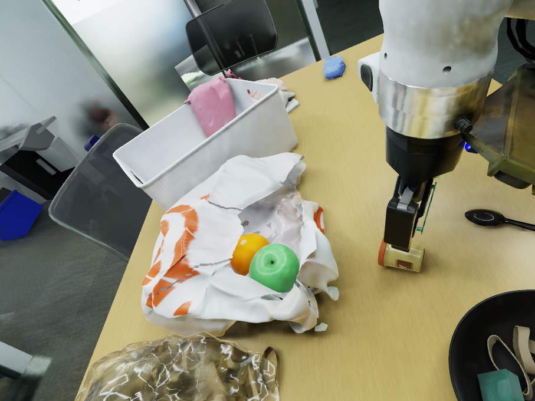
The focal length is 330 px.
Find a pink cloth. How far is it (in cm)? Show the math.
Pixel: (217, 95)
Opposite edges: (196, 116), (231, 93)
Size in pixels = √((231 − 196)² + (116 − 93)²) = 42 px
Physical size ≈ 11.9 cm
Depth = focal length × physical size ÷ size in pixels = 330 × 11.9 ÷ 42 = 93.5 cm
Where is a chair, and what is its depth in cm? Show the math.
Pixel: (276, 38)
Opposite edges: (190, 50), (271, 17)
Size in pixels = √((271 − 190)² + (50 − 17)²) = 87 px
Physical size ≈ 59.1 cm
Depth = focal length × physical size ÷ size in pixels = 330 × 59.1 ÷ 87 = 224.2 cm
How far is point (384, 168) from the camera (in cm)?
65.5
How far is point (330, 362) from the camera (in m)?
0.42
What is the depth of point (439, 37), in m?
0.21
